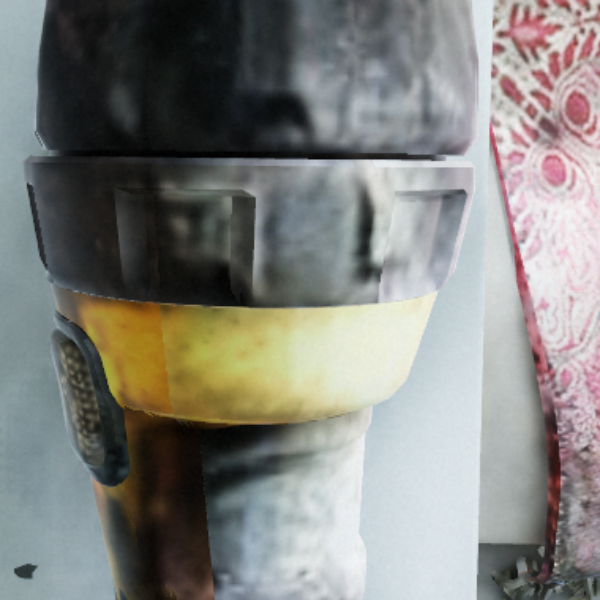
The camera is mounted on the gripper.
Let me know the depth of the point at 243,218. Roughly 10.2 cm from the viewpoint.
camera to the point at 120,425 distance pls Around 11.9 cm.
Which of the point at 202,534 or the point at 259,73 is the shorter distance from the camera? The point at 259,73 is closer.
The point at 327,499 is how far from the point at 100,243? It comes to 5.2 cm.
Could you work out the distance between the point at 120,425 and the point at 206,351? Estimated: 2.1 cm.
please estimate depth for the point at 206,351 Roughly 10.8 cm from the viewpoint.
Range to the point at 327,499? About 12.6 cm from the camera.
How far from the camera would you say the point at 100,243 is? The camera is 10.5 cm from the point at 100,243.
